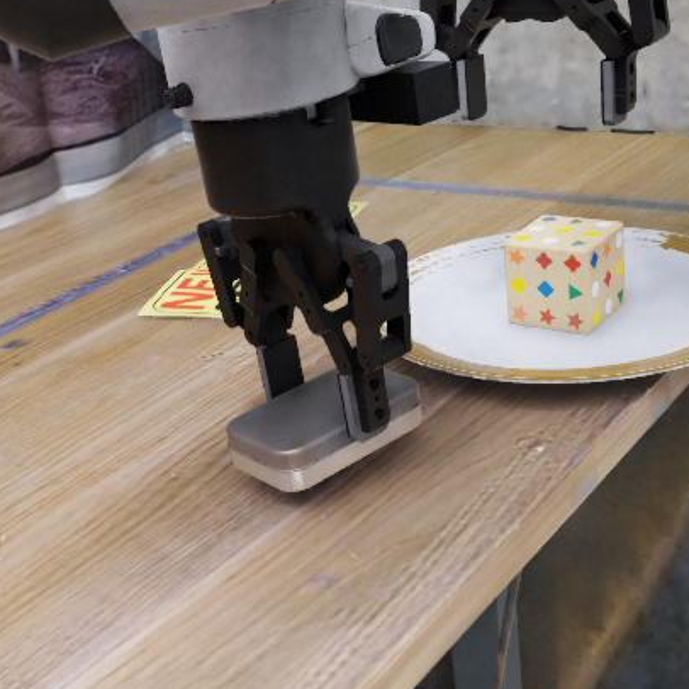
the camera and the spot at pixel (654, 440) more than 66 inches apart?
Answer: No.
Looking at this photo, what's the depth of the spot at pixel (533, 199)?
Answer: The depth is 39.1 inches.
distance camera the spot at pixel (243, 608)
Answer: Somewhere near 19.6 inches.
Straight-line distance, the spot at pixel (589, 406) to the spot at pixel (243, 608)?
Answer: It comes to 9.4 inches.
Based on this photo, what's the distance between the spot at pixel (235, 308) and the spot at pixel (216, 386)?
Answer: Looks like 4.7 inches.
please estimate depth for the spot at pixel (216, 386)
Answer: Around 28.0 inches.
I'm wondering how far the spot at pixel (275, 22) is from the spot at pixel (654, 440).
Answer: approx 36.8 inches
